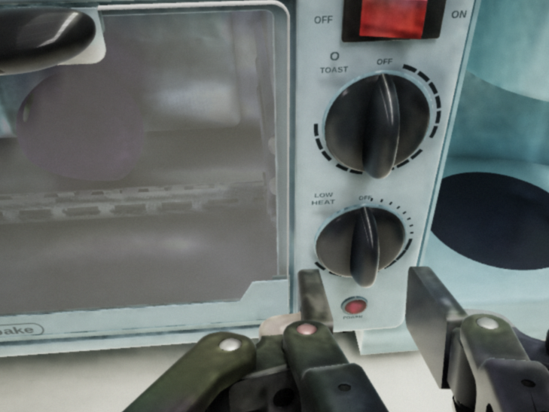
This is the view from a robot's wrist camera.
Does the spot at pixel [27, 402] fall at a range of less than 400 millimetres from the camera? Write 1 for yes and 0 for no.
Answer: 1
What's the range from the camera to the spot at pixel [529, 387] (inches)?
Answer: 3.7 inches
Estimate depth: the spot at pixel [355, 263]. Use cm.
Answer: 20.5 centimetres
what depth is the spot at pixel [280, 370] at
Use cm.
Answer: 11.7 centimetres
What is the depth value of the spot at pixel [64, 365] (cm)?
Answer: 27.3 centimetres
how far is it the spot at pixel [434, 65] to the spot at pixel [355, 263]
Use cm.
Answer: 8.0 centimetres
